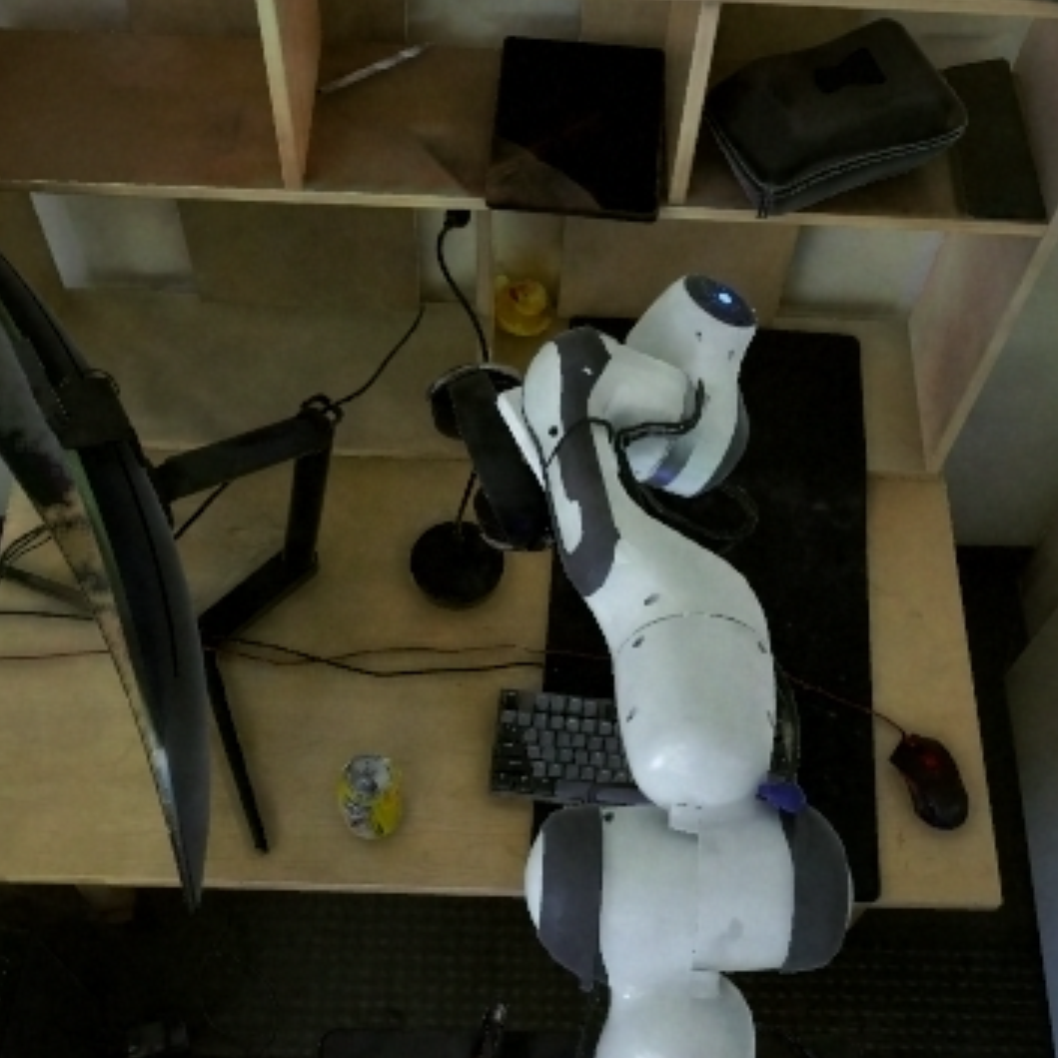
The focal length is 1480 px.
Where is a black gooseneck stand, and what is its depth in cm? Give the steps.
Position in the image: (448, 552)
Endpoints: (436, 524), (503, 577)
Apparent size = √((503 − 436)² + (577 − 524)²) = 85 px
Physical size ≈ 11.2 cm
Distance = focal length × physical size ÷ apparent size = 1480 × 11.2 ÷ 85 = 195.0 cm
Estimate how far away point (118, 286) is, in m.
2.08
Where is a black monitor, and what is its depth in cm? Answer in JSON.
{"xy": [94, 526], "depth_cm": 126.6}
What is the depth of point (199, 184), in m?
1.52
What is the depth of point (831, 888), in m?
0.95
